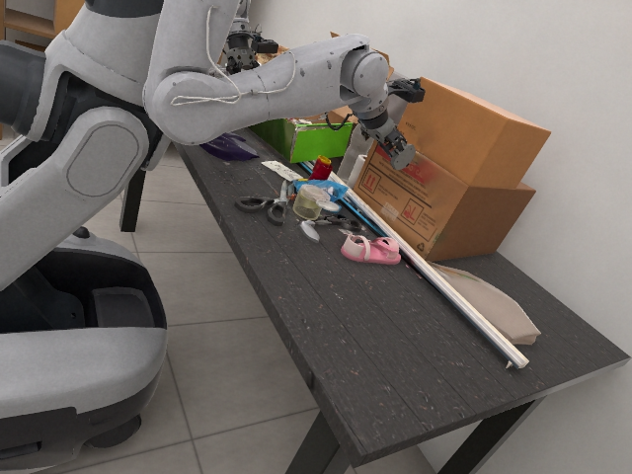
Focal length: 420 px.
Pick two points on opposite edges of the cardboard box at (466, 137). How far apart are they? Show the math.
Real span ≈ 31.6 cm
Edges: (405, 109), (529, 167)
Span in pixels = √((529 − 405)² + (167 − 109)²) = 137 px
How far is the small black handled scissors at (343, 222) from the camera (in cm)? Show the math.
Real span ≈ 9.5 cm
Edges: (324, 218), (362, 226)
Span in pixels = √((362 − 324)² + (226 − 218)²) = 39 px
Distance from the camera = focal length × real span ÷ span in pixels = 420 × 9.5 ÷ 39 = 102.3 cm
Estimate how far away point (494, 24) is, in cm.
127.9
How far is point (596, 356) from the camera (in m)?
0.893
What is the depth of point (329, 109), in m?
0.728
